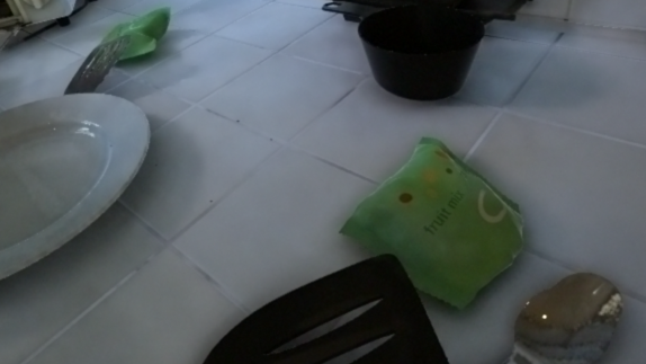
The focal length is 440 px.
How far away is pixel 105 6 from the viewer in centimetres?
63.3

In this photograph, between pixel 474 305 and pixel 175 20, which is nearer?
pixel 474 305

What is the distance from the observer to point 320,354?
0.597ft

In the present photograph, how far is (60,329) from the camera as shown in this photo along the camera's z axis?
0.23m

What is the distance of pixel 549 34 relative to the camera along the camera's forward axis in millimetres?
410

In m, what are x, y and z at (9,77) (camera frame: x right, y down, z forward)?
(-0.380, -0.126, 0.473)

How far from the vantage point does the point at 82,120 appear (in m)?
0.35

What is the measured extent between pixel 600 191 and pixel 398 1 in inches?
9.84

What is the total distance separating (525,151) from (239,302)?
7.85 inches

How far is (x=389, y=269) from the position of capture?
190mm

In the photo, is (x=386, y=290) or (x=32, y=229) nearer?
(x=386, y=290)

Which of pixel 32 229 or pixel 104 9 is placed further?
pixel 104 9

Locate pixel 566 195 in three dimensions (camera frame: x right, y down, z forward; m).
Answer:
(0.132, 0.003, 0.273)

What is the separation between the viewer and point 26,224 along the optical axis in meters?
0.28

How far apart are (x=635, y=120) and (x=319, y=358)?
0.871ft

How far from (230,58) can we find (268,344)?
0.33 metres

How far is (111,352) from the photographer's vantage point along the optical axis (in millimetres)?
223
